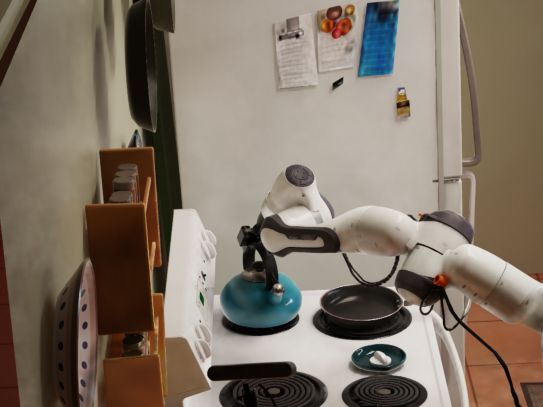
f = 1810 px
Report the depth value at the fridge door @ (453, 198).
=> 4.84 m
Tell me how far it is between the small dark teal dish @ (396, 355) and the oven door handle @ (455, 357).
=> 0.20 m
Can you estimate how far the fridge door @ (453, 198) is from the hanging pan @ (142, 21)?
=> 1.48 m
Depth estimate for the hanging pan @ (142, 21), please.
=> 3.62 m
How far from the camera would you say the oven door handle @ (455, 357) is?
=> 4.44 m
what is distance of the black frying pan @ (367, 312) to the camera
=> 4.53 m
